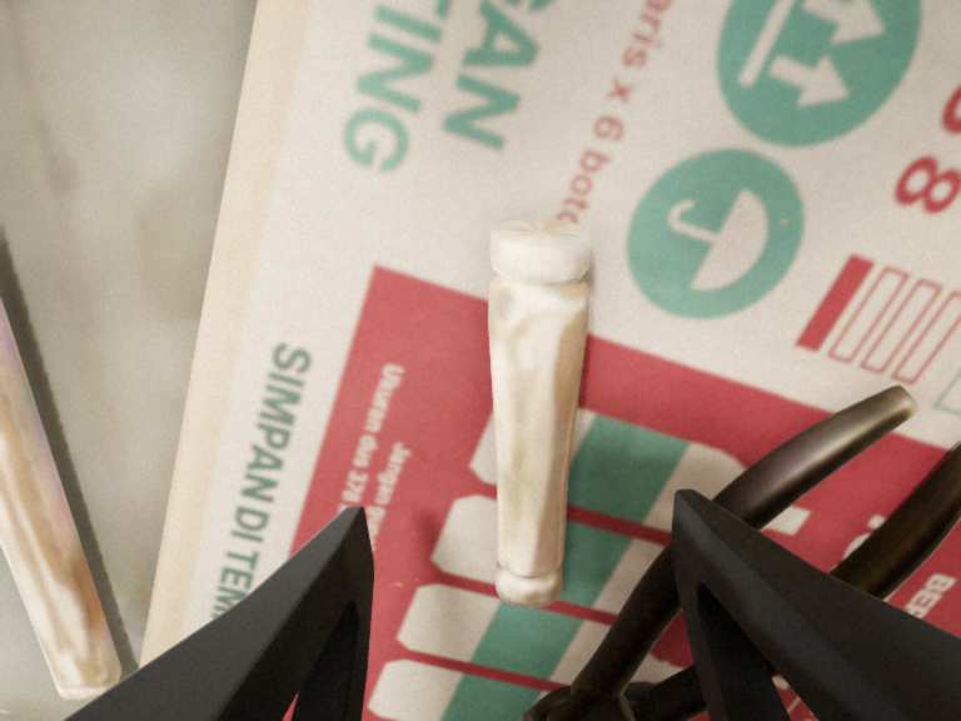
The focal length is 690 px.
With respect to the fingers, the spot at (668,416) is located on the right.
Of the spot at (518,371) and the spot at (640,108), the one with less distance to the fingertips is the spot at (518,371).
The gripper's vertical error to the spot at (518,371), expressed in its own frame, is 2.1 cm up.
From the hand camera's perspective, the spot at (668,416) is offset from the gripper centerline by 0.2 cm up.
